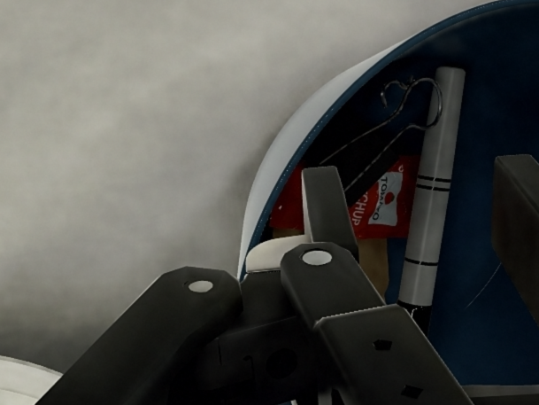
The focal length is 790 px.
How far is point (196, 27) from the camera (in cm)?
24.6
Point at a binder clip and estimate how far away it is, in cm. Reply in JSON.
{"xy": [361, 149], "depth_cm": 26.9}
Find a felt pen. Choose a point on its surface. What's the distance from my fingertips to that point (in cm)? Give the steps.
Where the fingertips would meet: pixel (414, 203), depth ≈ 17.0 cm
Felt pen: pixel (430, 184), depth ≈ 27.2 cm
Ahead = object depth - fingertip depth = 27.2 - 17.0 = 10.2 cm
Right of the fingertips ≈ 2.7 cm
Down from the fingertips ≈ -0.2 cm
Total distance = √(ahead² + right² + down²) = √(10.2² + 2.7² + (-0.2)²) = 10.6 cm
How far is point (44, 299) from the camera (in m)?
0.256
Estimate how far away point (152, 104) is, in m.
0.248
